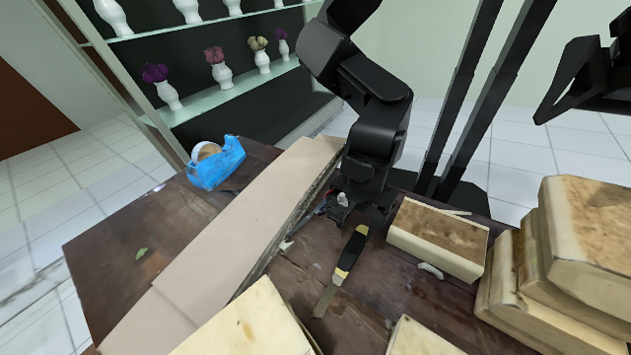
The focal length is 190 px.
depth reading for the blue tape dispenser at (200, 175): 54.7 cm
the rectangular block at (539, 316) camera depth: 21.2 cm
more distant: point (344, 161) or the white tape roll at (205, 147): the white tape roll at (205, 147)
